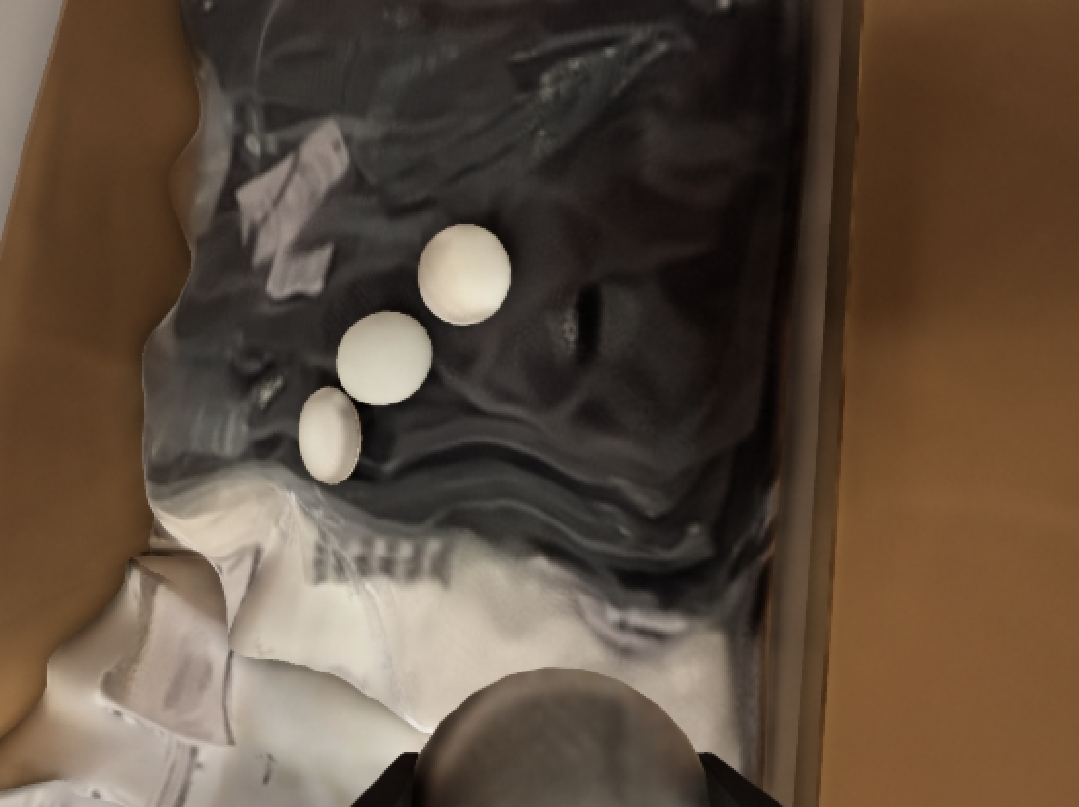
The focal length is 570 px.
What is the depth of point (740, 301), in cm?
22.5
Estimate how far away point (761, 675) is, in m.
0.22
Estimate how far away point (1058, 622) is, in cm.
14.6
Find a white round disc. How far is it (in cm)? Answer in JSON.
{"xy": [389, 371], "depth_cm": 25.1}
